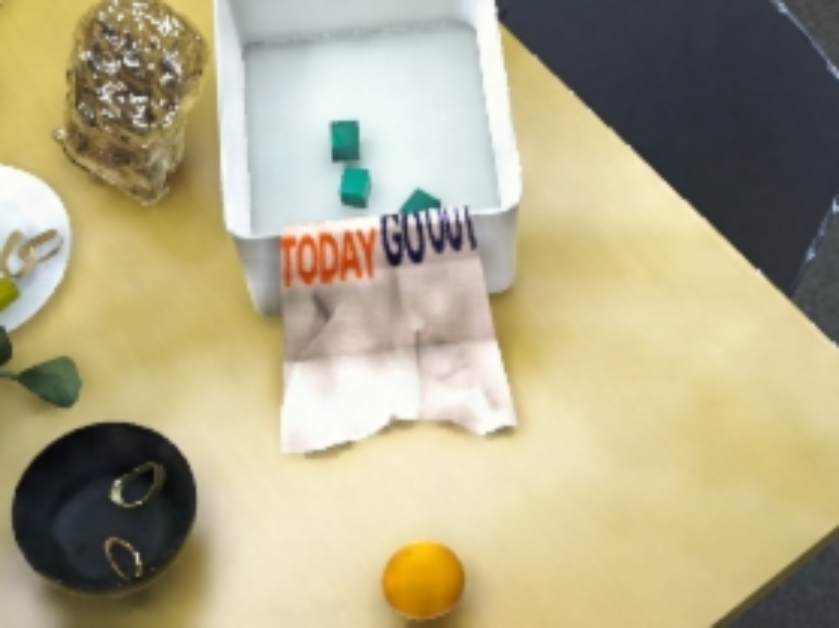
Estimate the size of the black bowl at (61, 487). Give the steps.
True span ≈ 17.0 cm
Edges: (12, 510), (196, 510)
Span in pixels = 196 − 12 = 184 px
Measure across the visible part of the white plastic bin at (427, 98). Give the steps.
True span ≈ 29.2 cm
Edges: (220, 132), (509, 100)
Span in pixels = √((509 − 220)² + (132 − 100)²) = 291 px
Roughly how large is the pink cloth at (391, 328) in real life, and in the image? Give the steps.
True span ≈ 20.5 cm
Edges: (283, 339), (491, 318)
Span in pixels = √((491 − 283)² + (339 − 318)²) = 209 px
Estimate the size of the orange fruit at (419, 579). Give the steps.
True span ≈ 7.6 cm
Edges: (380, 579), (464, 579)
Span in pixels = 464 − 380 = 84 px
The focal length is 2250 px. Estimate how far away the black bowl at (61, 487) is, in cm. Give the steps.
Distance from the camera = focal length × true span / span in pixels = 2250 × 17.0 / 184 = 207.9 cm
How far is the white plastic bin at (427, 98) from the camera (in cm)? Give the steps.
Distance from the camera = focal length × true span / span in pixels = 2250 × 29.2 / 291 = 225.8 cm
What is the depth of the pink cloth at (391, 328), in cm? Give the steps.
Distance from the camera = focal length × true span / span in pixels = 2250 × 20.5 / 209 = 220.7 cm
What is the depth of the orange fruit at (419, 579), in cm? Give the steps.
Distance from the camera = focal length × true span / span in pixels = 2250 × 7.6 / 84 = 203.6 cm
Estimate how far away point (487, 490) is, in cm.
214.5
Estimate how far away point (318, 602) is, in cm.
207.9
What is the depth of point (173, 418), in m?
2.20
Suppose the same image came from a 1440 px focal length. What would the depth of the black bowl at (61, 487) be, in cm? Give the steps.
Distance from the camera = focal length × true span / span in pixels = 1440 × 17.0 / 184 = 133.0 cm
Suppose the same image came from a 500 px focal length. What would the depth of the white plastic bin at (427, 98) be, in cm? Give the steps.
Distance from the camera = focal length × true span / span in pixels = 500 × 29.2 / 291 = 50.2 cm
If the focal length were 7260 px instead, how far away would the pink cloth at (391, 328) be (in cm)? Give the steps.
Distance from the camera = focal length × true span / span in pixels = 7260 × 20.5 / 209 = 712.1 cm
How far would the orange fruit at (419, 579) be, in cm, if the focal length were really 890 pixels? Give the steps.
Distance from the camera = focal length × true span / span in pixels = 890 × 7.6 / 84 = 80.5 cm
